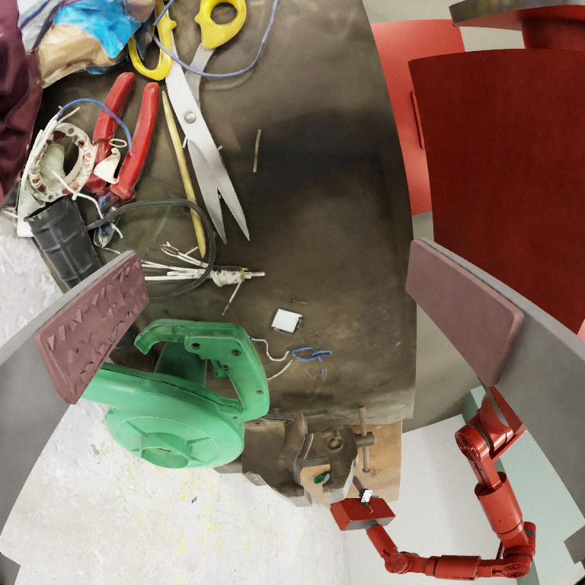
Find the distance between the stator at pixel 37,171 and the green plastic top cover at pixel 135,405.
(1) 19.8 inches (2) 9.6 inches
(2)

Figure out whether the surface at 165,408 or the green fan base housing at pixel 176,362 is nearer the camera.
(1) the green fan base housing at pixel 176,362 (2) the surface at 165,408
(2)

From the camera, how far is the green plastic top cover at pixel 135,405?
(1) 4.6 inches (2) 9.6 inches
(2)

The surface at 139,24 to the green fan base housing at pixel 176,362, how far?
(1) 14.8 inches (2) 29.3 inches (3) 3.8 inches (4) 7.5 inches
(1)

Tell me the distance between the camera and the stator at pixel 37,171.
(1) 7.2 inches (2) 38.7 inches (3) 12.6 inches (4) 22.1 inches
(1)

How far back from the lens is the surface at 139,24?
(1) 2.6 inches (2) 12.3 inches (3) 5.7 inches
(3)

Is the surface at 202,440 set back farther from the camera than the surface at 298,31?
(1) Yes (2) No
(1)

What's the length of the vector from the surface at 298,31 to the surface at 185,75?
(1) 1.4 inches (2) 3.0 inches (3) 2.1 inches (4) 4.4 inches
(4)

